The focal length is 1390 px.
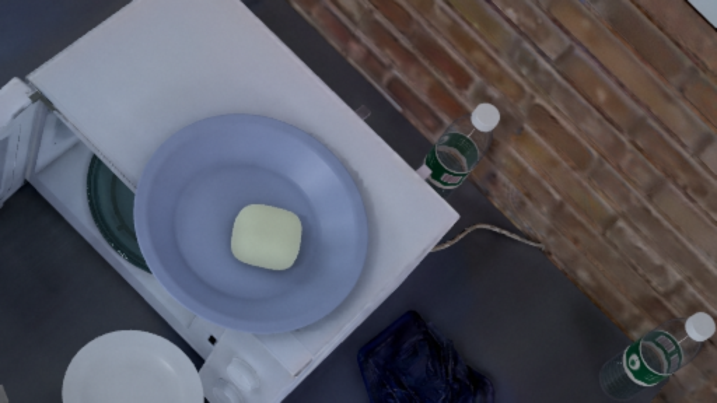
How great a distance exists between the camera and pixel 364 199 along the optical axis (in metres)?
1.63

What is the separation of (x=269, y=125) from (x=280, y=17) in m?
0.46

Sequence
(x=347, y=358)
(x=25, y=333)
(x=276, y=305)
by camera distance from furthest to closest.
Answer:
1. (x=347, y=358)
2. (x=25, y=333)
3. (x=276, y=305)

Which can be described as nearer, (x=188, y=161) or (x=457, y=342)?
(x=188, y=161)

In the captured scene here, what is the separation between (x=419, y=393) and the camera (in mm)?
1813

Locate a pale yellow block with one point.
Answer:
(261, 239)

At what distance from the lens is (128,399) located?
5.036ft

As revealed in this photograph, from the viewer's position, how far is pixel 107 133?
1565 millimetres

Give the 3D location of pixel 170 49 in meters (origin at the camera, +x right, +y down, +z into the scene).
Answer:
(-0.222, -0.179, 1.635)

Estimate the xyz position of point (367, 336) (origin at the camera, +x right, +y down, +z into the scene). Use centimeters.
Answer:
(1.2, 18.0, 184.8)

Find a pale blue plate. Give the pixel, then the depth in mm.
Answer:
(209,191), 1570 mm

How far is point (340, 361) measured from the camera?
71.71 inches

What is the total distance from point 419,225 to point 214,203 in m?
0.25

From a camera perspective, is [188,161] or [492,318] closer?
[188,161]

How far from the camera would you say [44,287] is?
5.722ft

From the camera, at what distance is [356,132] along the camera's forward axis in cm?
166.4

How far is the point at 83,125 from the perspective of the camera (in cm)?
156.1

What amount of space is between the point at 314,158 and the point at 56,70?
31.0 cm

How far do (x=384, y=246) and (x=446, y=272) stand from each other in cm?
33.0

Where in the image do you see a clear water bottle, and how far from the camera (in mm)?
(633, 368), 1831 mm
